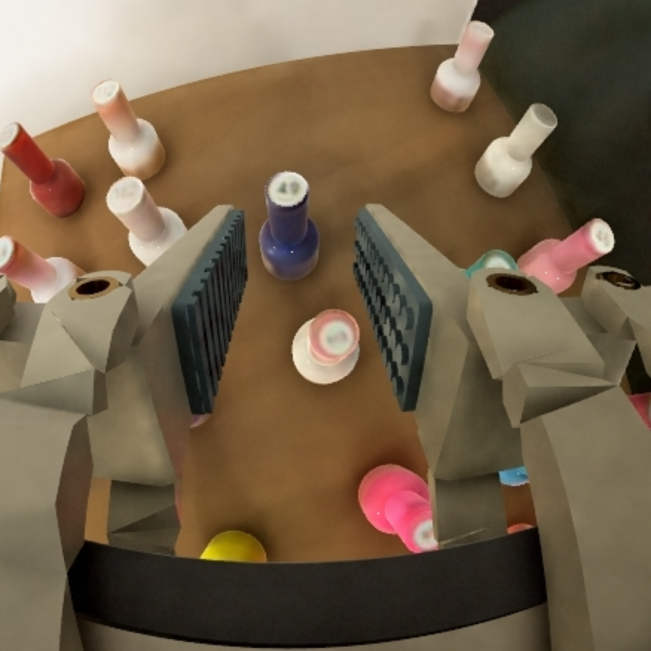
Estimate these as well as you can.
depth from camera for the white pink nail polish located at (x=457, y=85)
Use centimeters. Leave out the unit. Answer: 21.0
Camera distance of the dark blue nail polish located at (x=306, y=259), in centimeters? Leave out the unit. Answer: 18.3
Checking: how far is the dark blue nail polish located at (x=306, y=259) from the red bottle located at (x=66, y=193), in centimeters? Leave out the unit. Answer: 14.8
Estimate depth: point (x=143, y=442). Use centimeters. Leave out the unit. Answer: 4.3
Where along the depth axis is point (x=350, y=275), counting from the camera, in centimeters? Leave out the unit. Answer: 20.9
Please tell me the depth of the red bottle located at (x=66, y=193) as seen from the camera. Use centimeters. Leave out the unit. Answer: 18.5
